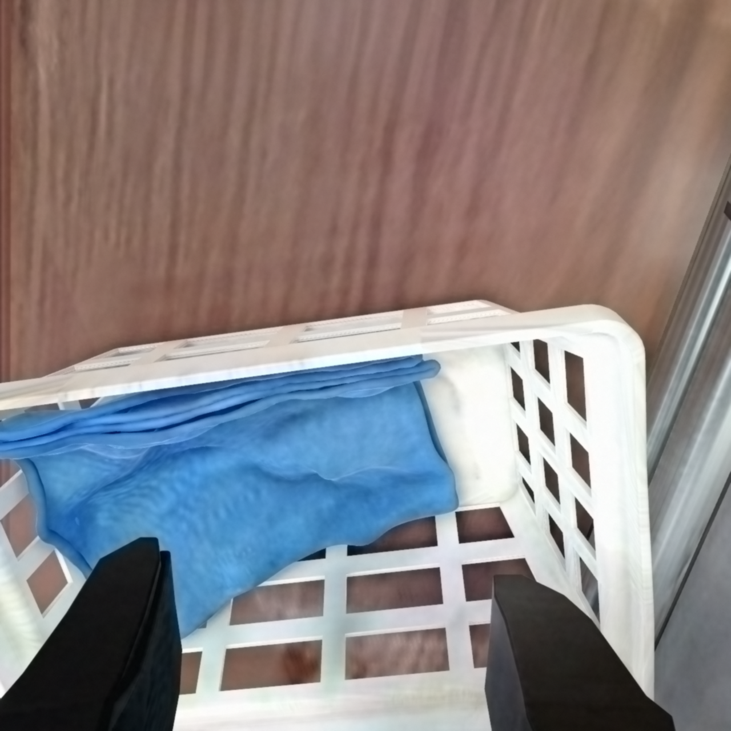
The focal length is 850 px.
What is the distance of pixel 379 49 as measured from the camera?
0.191 metres

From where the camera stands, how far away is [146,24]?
0.191 metres

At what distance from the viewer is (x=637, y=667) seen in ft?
0.616

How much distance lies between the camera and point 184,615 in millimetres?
220

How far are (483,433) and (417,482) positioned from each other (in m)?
0.023

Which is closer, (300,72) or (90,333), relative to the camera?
(300,72)

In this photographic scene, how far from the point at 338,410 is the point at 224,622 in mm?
64

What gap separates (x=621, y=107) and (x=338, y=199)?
69 mm

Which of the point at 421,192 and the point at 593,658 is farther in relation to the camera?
the point at 421,192

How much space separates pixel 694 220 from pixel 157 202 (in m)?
0.131

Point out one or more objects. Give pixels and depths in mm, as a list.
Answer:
- white basket (476, 335): 150 mm

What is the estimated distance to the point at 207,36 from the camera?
19.1cm

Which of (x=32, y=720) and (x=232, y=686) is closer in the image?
(x=32, y=720)

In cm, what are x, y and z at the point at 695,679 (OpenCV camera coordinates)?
(7.4, 7.0, 19.0)

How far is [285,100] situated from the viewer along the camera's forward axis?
0.197 m

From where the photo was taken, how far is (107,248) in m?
0.214

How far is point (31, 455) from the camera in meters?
0.164

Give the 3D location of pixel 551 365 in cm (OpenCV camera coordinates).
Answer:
(4.1, 0.0, 18.5)
